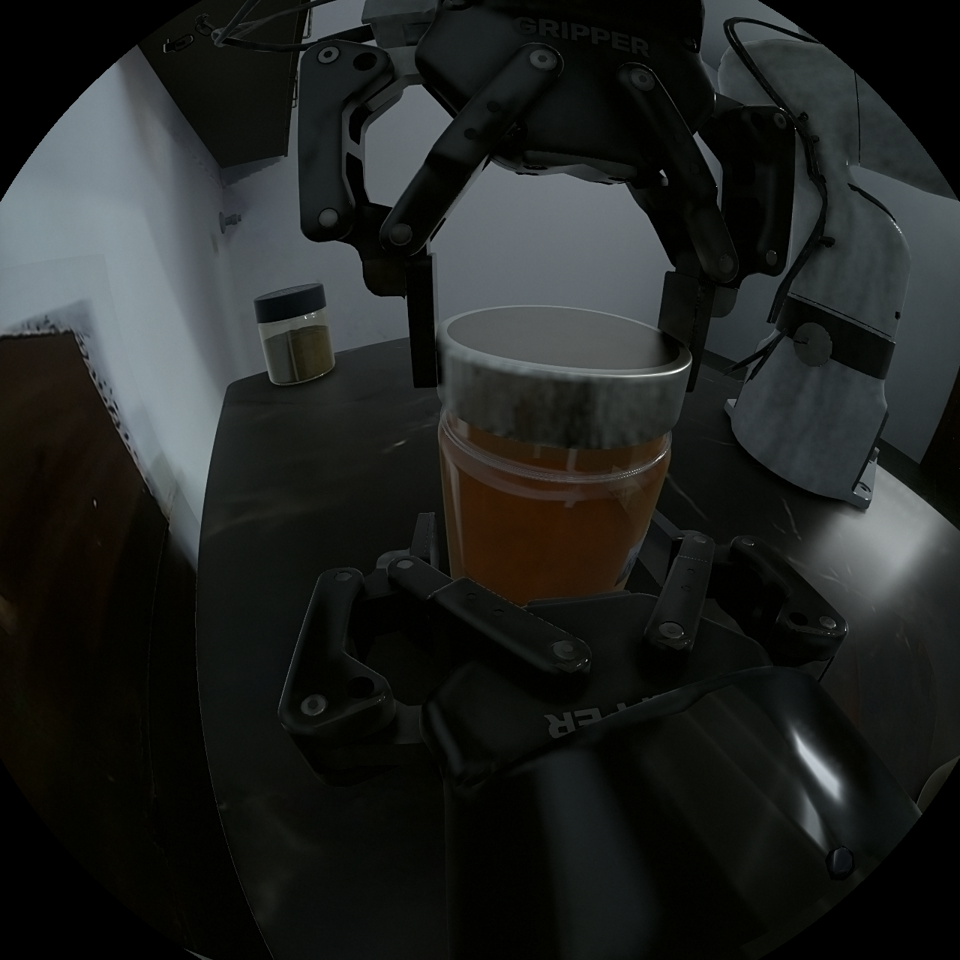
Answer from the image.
The surface at (422, 500) vs. the surface at (843, 524) — which is nearer the gripper?
Answer:
the surface at (422, 500)
Does the surface at (305, 452) lie left or right of the jaws?
Answer:
left
Estimate how far from the lens the surface at (305, 452) is. Give it in centimetres.
Answer:
28.3 centimeters
